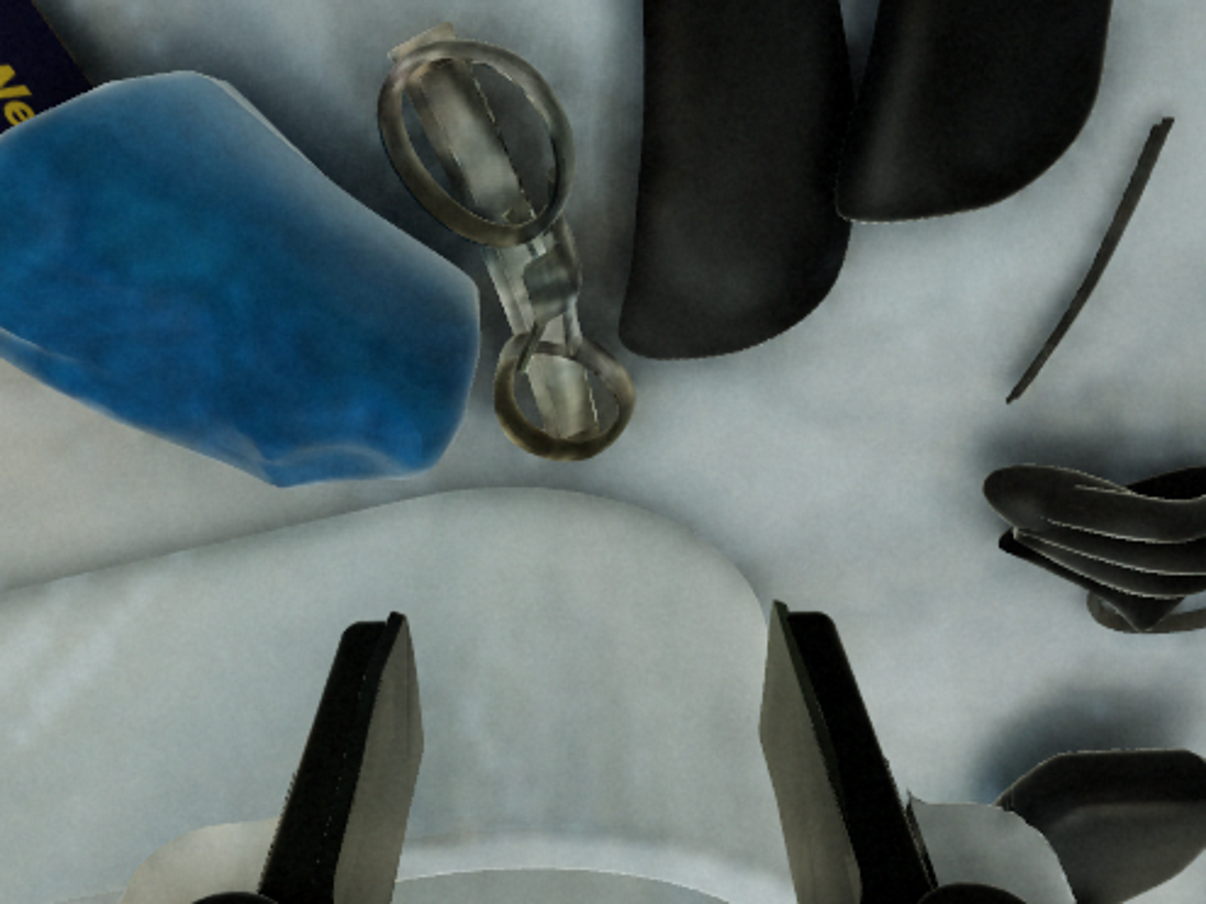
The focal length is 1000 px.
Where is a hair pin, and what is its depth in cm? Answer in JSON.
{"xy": [1136, 176], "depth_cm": 15.2}
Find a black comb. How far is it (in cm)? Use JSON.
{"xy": [1012, 30], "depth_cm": 13.1}
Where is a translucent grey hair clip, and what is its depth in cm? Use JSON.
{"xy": [534, 286], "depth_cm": 15.1}
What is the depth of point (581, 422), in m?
0.175
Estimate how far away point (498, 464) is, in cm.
18.7
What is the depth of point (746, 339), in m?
0.163
